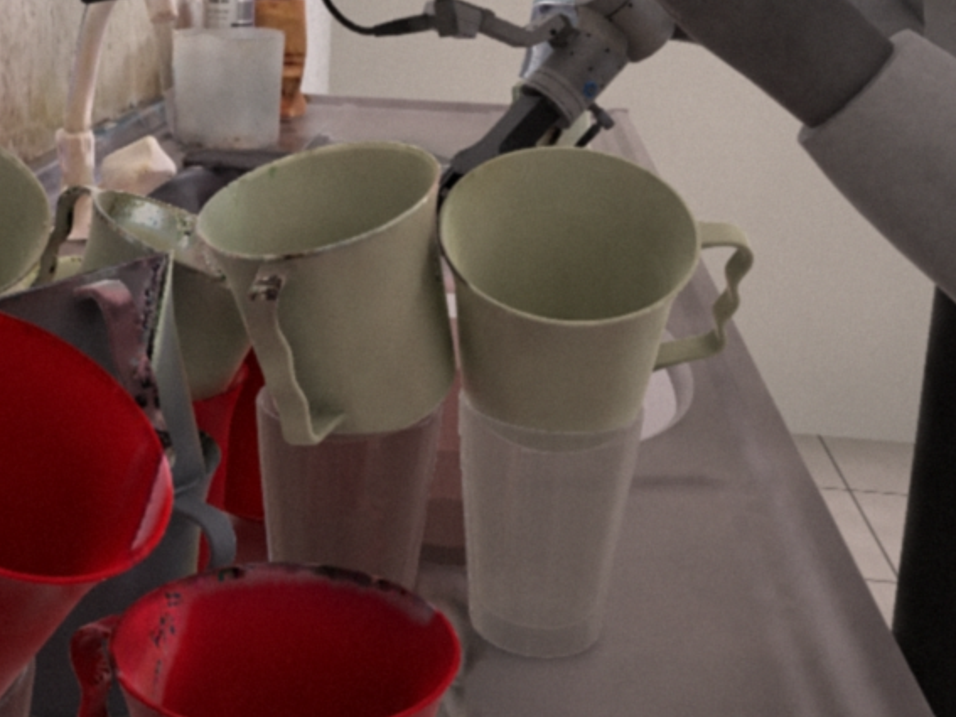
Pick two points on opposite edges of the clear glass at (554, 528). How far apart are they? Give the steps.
Real size ≈ 5.8 cm
Endpoints: (463, 519), (620, 535)
Size in the image = √((620 − 463)² + (535 − 519)²) = 158 px
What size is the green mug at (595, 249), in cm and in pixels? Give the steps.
Real size ≈ 10.1 cm
Endpoints: (595, 150), (595, 431)
Size in the image = 431 − 150 = 281 px
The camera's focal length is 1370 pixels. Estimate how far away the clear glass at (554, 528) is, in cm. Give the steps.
Distance from the camera = focal length × real size / size in the image = 1370 × 5.8 / 158 = 50.3 cm
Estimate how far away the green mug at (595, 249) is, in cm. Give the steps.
Distance from the camera = focal length × real size / size in the image = 1370 × 10.1 / 281 = 49.2 cm
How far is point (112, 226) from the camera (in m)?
0.51
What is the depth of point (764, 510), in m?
0.64
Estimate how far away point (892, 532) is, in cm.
263.9
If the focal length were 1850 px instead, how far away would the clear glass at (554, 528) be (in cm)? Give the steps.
Distance from the camera = focal length × real size / size in the image = 1850 × 5.8 / 158 = 67.9 cm
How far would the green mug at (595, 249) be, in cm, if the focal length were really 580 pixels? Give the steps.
Distance from the camera = focal length × real size / size in the image = 580 × 10.1 / 281 = 20.8 cm
